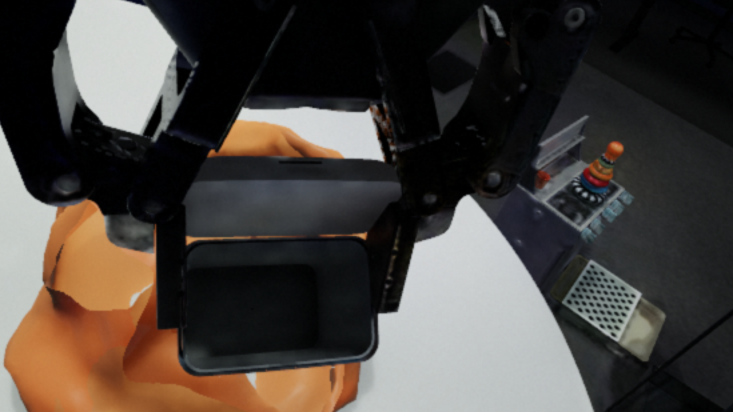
In this image, the surface at <540, 262> is behind the surface at <30, 134> by roughly 189.9 cm.
Going straight from the surface at <598, 215> to the surface at <498, 244> covers 158.4 cm.
The surface at <598, 215> has a depth from the camera of 202.9 cm.
